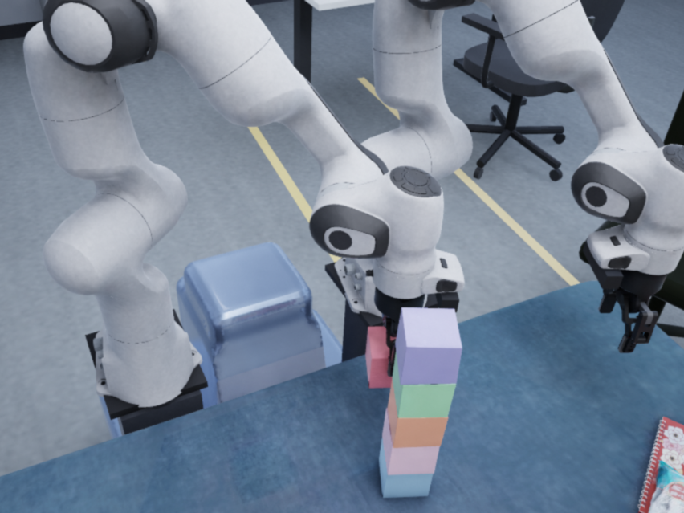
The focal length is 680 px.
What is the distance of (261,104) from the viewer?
81.1cm

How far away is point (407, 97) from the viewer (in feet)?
3.550

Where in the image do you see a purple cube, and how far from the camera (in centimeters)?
(421, 344), 84.4 centimeters

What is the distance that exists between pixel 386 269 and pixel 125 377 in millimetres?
497

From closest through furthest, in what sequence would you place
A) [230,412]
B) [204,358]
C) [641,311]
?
[641,311], [230,412], [204,358]

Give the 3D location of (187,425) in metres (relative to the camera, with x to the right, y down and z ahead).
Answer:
(-0.260, 0.283, 1.145)

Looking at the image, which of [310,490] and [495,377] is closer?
[310,490]

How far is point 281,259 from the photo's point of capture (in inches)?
56.86

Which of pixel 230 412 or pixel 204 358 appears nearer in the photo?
pixel 230 412

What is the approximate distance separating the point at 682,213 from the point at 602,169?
12.2cm

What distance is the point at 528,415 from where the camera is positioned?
119.4 cm

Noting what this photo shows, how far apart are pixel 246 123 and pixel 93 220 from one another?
0.262 metres

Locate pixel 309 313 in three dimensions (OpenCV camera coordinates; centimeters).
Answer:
(-6.7, 11.8, 140.6)

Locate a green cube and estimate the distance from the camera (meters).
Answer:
[427,396], 0.899 meters

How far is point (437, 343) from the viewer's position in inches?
33.32

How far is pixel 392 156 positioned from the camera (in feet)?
3.643

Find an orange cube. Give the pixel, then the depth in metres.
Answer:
(429, 425), 0.940 metres

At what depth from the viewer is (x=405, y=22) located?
102.6 centimetres

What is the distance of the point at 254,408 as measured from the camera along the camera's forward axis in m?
1.178

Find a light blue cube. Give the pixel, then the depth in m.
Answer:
[399, 485], 1.037 m

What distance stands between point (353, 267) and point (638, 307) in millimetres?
548
